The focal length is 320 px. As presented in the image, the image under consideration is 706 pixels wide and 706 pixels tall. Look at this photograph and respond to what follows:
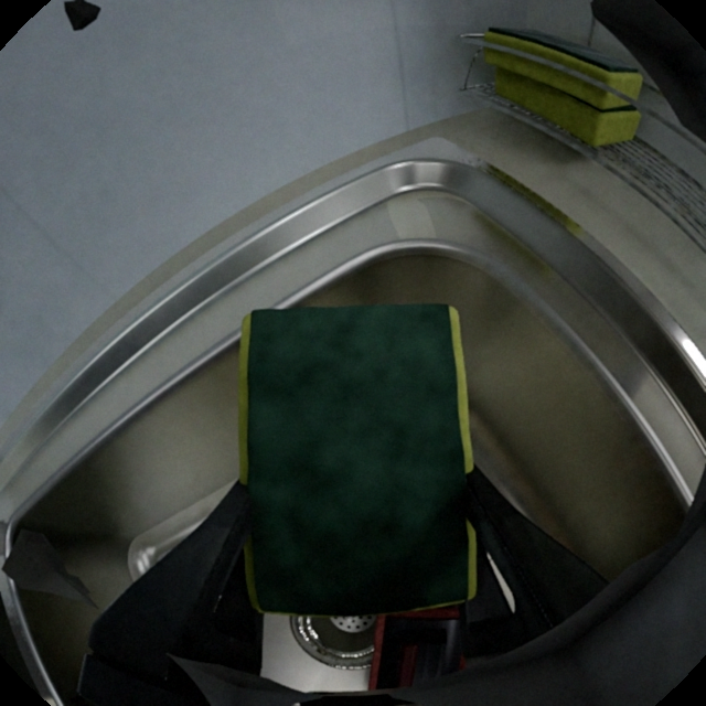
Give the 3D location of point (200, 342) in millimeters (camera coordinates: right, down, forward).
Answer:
(-83, -6, 161)

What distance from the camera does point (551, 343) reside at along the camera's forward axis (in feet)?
0.46

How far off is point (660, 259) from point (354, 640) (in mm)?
429

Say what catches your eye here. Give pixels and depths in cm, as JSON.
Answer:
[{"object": "wire rack", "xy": [560, 137], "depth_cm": 14.1}]

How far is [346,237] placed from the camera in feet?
0.57

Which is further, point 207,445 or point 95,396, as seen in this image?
point 207,445

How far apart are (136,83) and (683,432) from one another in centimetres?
31.8

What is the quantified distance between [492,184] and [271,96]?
0.14 meters

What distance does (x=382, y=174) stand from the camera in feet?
0.58

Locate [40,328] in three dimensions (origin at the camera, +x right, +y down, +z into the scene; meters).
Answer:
(-0.218, -0.017, 0.147)

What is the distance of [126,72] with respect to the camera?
83mm

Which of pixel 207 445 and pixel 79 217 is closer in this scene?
pixel 79 217

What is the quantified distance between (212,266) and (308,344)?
0.11 metres

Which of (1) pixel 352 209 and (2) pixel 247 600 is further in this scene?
(1) pixel 352 209

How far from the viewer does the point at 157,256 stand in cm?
17.7

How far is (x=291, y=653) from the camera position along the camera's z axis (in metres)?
0.23

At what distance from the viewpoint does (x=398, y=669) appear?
0.596ft

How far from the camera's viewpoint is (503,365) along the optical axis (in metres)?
0.20
